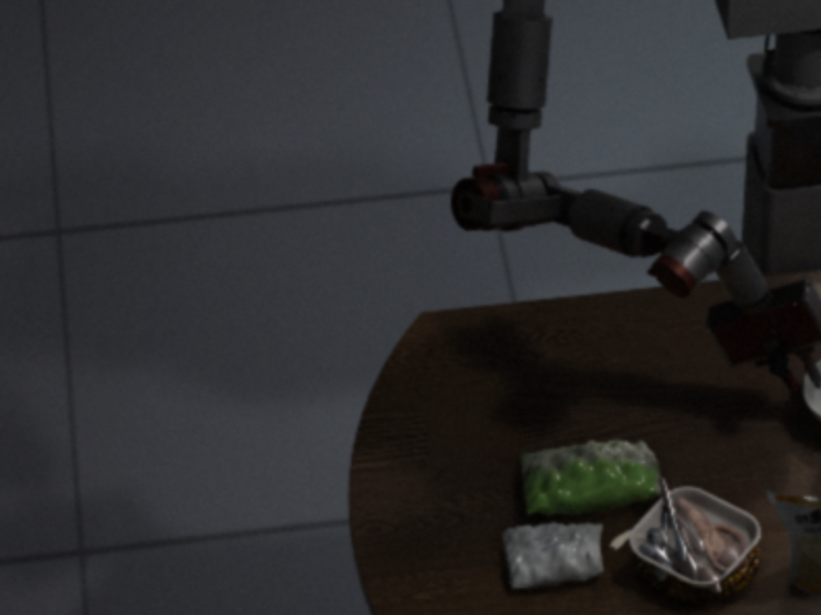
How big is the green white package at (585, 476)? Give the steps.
True span ≈ 18.7 cm
Edge pixels: (524, 484), (658, 468)
Span in pixels = √((658 - 524)² + (484 - 468)²) = 135 px
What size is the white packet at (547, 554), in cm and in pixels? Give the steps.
True span ≈ 12.6 cm
Edge pixels: (507, 558), (600, 549)
Span in pixels = √((600 - 507)² + (558 - 549)²) = 93 px
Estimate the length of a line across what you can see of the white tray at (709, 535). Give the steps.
True span ≈ 15.1 cm
Edge pixels: (649, 511), (739, 569)
Span in pixels = √((739 - 649)² + (569 - 511)²) = 107 px
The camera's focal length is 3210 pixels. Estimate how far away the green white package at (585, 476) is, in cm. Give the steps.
Distance from the camera = focal length · true span / span in pixels = 3210 · 18.7 / 135 = 444.6 cm
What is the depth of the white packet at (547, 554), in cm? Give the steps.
Distance from the camera = focal length · true span / span in pixels = 3210 · 12.6 / 93 = 434.9 cm
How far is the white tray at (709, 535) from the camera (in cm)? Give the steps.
Distance from the camera = focal length · true span / span in pixels = 3210 · 15.1 / 107 = 453.0 cm
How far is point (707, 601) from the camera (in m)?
4.288
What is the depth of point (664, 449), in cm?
448.5
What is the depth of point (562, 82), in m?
6.184
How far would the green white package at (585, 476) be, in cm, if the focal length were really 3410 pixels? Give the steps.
Distance from the camera = focal length · true span / span in pixels = 3410 · 18.7 / 135 = 472.3 cm
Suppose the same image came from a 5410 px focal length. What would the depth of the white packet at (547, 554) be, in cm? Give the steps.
Distance from the camera = focal length · true span / span in pixels = 5410 · 12.6 / 93 = 733.0 cm
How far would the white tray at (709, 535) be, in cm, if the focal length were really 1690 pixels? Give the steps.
Distance from the camera = focal length · true span / span in pixels = 1690 · 15.1 / 107 = 238.5 cm
